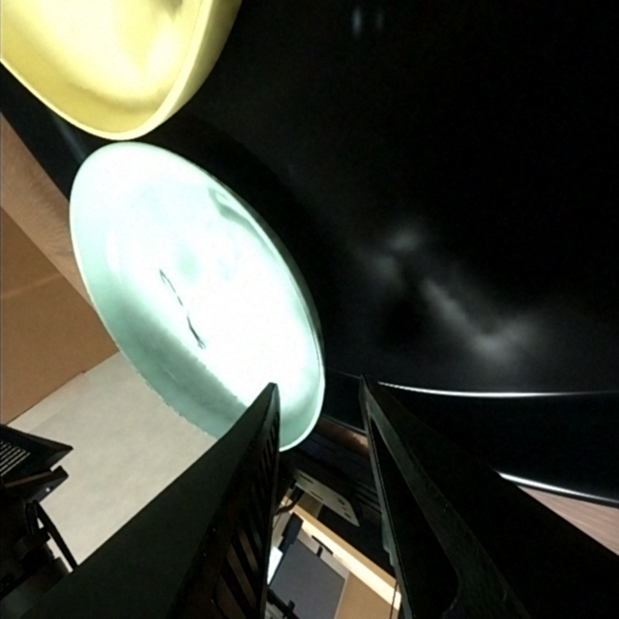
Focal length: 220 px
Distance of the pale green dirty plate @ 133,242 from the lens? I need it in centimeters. 14.3 cm
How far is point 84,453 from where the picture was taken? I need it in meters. 0.556 m
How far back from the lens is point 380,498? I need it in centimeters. 7.3 cm
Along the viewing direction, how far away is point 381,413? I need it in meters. 0.065 m
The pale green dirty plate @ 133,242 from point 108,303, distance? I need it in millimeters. 62 mm
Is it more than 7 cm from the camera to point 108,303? yes
